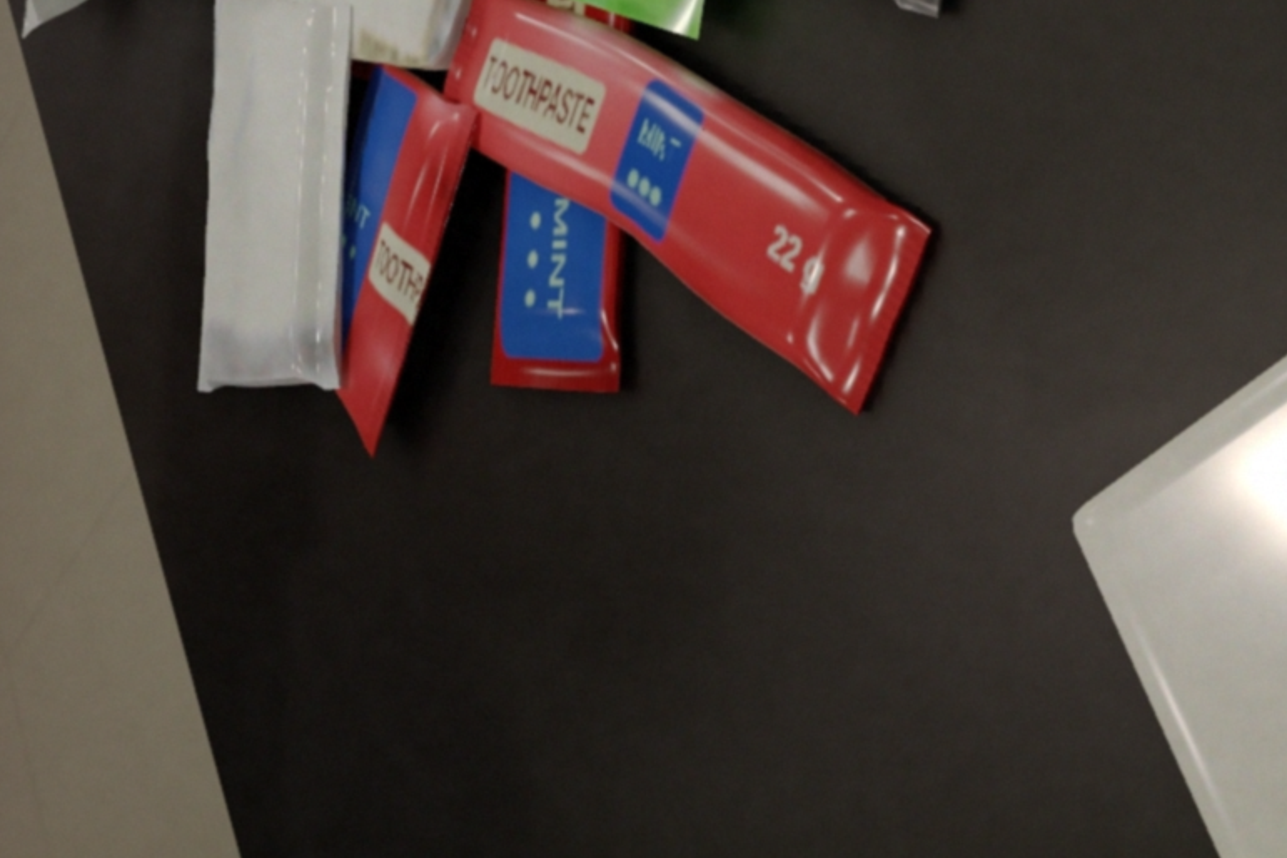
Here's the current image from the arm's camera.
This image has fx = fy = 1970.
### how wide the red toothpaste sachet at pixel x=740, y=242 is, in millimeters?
37

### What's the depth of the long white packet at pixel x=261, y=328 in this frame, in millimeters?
503

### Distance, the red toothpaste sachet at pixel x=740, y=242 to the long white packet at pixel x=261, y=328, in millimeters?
172

